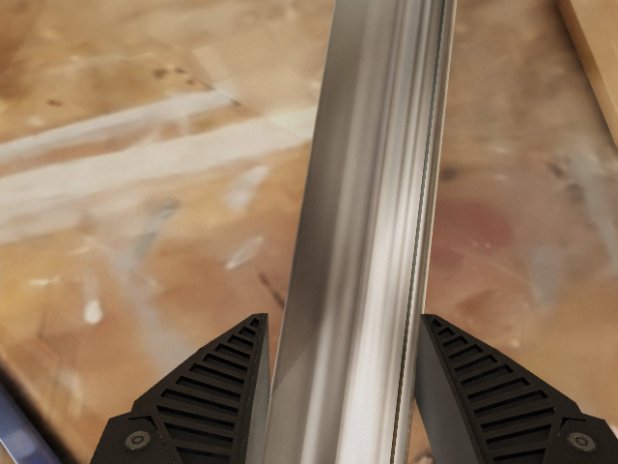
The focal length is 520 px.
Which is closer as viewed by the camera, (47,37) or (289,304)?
(289,304)

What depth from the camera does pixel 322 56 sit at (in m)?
0.234

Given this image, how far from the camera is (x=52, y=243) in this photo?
21.0 cm

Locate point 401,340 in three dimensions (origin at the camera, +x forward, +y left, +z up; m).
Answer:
(0.151, -0.027, -0.032)

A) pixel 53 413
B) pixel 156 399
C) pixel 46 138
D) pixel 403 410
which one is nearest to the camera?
pixel 156 399

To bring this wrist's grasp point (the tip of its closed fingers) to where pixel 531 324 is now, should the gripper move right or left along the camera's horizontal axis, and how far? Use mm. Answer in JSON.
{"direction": "right", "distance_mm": 81}

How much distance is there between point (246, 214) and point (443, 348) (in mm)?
112

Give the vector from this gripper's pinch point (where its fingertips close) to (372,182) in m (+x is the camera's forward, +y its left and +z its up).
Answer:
(0.013, -0.010, 0.050)

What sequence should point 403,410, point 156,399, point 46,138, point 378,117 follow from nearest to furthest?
point 156,399 → point 403,410 → point 378,117 → point 46,138

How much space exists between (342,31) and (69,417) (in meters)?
0.173

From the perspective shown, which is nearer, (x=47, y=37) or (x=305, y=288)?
(x=305, y=288)

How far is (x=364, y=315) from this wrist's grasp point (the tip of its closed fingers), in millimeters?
13

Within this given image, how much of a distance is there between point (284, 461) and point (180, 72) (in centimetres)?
16.6

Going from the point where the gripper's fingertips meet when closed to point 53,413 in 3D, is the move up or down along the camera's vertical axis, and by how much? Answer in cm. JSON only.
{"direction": "down", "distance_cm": 3.4}

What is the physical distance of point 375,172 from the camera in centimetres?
16.5

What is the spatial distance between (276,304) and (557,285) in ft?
0.383

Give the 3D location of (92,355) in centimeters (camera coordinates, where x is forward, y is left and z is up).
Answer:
(20.1, 8.4, -4.8)

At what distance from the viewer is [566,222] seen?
222 mm

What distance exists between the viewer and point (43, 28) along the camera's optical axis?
0.757 ft

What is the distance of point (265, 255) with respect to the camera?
21.3 cm

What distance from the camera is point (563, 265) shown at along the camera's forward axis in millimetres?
218

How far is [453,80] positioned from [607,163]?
77 millimetres

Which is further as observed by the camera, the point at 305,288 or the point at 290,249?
the point at 290,249

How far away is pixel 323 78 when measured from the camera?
0.175 meters

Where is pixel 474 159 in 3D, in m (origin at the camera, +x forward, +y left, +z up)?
(0.226, -0.072, 0.031)

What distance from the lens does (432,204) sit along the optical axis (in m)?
0.160

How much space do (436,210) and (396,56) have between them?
0.072 metres
